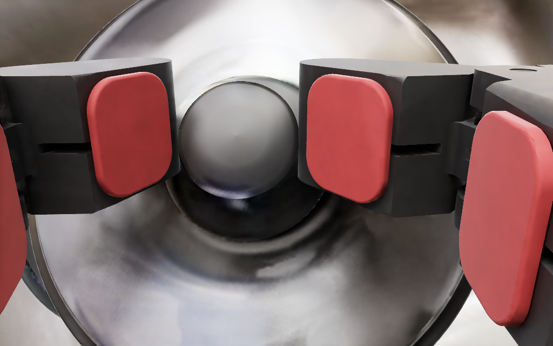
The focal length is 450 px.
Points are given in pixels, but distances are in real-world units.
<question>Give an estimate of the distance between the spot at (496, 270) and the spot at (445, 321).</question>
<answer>Approximately 4.1 inches.</answer>
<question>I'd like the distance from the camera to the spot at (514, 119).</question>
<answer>Approximately 2.9 inches.</answer>
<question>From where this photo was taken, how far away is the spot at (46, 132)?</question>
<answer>Approximately 4.6 inches.</answer>
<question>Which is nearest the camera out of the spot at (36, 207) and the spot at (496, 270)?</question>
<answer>The spot at (496, 270).</answer>
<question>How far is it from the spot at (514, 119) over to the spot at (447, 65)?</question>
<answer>Approximately 2.5 inches.</answer>
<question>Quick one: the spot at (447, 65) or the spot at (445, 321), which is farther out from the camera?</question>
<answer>The spot at (445, 321).</answer>
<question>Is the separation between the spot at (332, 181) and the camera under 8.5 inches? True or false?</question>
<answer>True.</answer>
